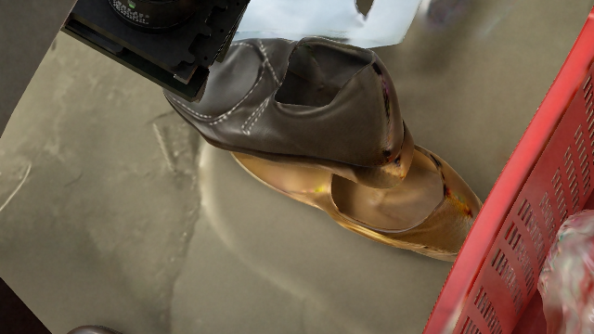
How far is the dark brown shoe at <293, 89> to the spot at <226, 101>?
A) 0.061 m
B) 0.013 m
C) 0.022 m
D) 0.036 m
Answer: A
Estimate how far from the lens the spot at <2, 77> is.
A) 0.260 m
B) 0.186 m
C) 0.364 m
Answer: A
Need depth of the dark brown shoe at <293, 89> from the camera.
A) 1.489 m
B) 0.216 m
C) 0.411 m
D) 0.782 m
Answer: D
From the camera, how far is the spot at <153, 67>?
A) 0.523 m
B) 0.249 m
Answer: A
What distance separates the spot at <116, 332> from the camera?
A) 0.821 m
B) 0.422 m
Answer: A
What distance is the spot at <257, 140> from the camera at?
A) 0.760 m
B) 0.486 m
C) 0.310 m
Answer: A
